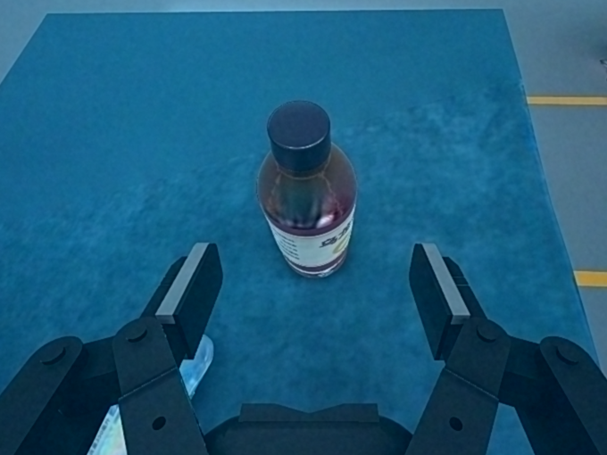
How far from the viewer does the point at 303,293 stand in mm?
305

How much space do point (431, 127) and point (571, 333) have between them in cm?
24.9

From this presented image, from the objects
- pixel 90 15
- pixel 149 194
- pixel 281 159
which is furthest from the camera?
pixel 90 15

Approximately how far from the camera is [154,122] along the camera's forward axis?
0.395 m

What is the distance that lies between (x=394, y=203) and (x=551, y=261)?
160mm

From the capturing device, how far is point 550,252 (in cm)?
30.0

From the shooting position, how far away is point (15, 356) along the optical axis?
0.304m

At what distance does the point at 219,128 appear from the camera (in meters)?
0.386

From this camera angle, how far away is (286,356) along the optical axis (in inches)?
11.25

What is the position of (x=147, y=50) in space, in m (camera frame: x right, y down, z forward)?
(-0.219, -0.254, 0.447)

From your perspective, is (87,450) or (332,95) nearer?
(87,450)

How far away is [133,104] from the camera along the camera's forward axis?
40.9cm

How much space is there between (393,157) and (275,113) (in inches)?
9.36

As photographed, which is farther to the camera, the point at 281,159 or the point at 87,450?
the point at 281,159

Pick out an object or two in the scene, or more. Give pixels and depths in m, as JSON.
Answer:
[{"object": "brown tea bottle", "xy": [316, 235], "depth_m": 0.197}]

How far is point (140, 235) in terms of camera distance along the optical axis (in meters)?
0.339

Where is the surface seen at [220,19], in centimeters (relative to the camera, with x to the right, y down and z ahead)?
(-12.4, -31.7, 46.4)

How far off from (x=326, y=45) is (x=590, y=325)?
1128 millimetres
